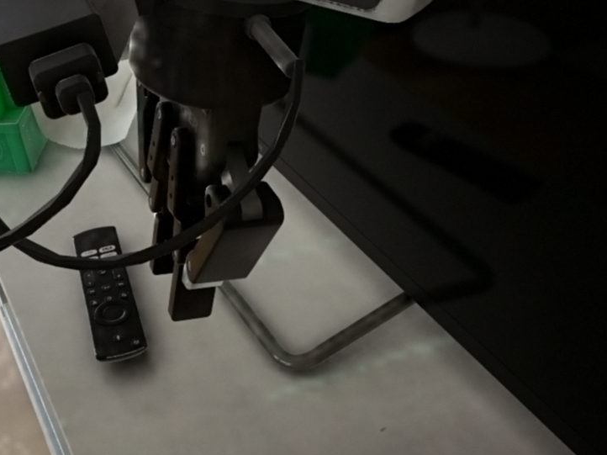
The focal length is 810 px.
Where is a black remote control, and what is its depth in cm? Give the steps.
Location: (113, 340)
Opposite edges: (88, 318), (137, 308)
Apparent size = √((137 − 88)² + (318 − 308)²) = 50 px
True size ≈ 3.9 cm
Depth = focal length × true size ÷ apparent size = 810 × 3.9 ÷ 50 = 63.2 cm
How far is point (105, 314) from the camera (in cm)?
62.7
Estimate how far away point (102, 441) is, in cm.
55.4
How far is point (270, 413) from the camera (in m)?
0.560
